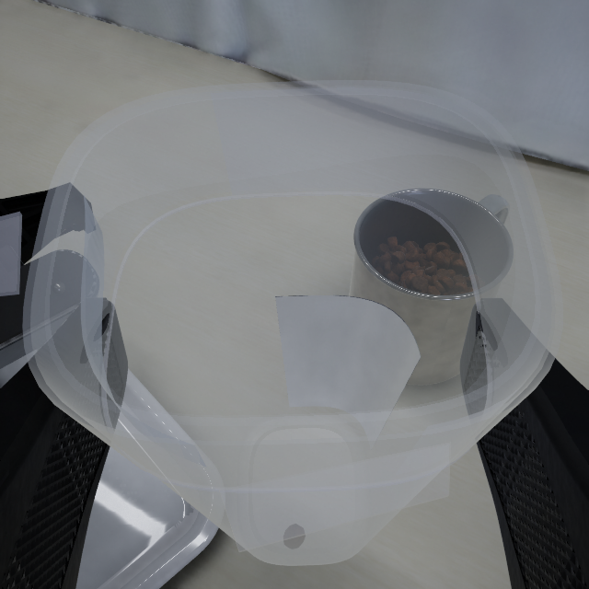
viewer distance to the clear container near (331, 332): 20.0 cm
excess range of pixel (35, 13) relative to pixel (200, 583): 36.4 cm
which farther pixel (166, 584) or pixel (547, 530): Pixel (166, 584)
